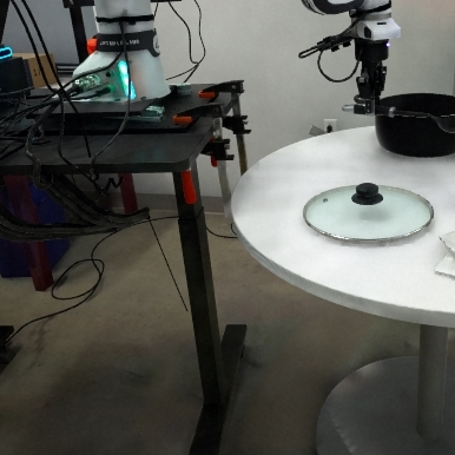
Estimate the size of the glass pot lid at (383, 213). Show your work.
Physical size ~ 24.3 cm
Edges: (303, 213), (433, 213)
Size in pixels = 433 - 303 = 130 px
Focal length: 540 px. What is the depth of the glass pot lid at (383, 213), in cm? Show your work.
Distance = focal length * physical size / size in pixels = 540 * 24.3 / 130 = 100.9 cm
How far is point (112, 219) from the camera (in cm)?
102.7
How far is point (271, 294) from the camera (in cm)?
207.0
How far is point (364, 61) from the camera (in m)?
1.179
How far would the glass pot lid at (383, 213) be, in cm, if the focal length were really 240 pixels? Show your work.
Distance = focal length * physical size / size in pixels = 240 * 24.3 / 130 = 44.9 cm
